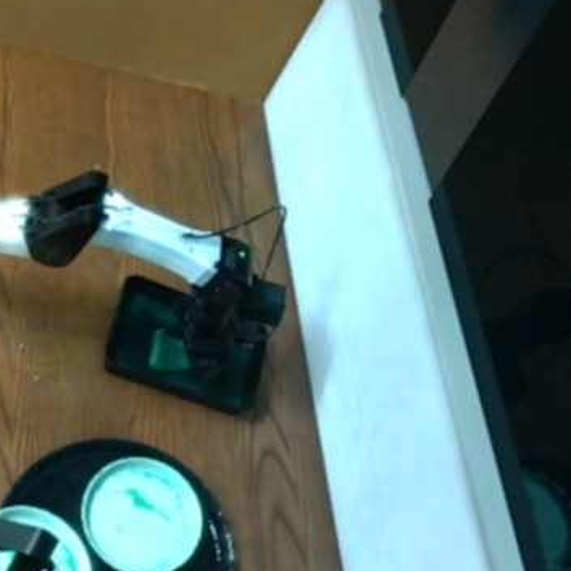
Question: What's the depth of the pale green plate at column 137, row 500 in this frame?
Answer: 137 centimetres

Question: Less than 86 centimetres between the lens and point column 266, row 29? Reply YES or NO.
Answer: NO

Question: What's the camera depth reading for point column 263, row 31?
Answer: 183 centimetres

Question: What's the camera depth reading for point column 545, row 441?
Answer: 115 centimetres

Question: Point column 26, row 279 — depth?
Answer: 151 centimetres

Question: How far does point column 400, row 484 lie from the point of view of this shot?
Answer: 136 centimetres

